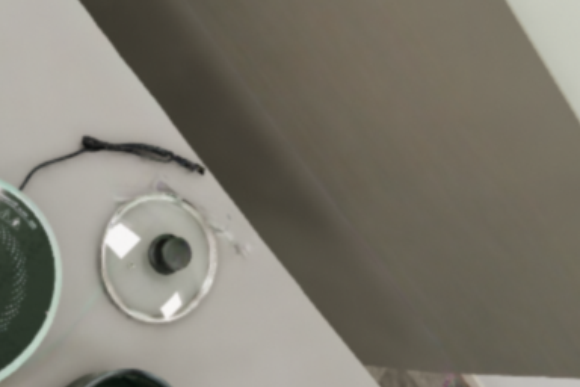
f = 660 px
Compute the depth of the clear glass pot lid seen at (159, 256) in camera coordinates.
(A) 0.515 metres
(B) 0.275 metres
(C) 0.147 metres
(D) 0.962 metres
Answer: D
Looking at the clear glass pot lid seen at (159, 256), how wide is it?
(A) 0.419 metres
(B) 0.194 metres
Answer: B
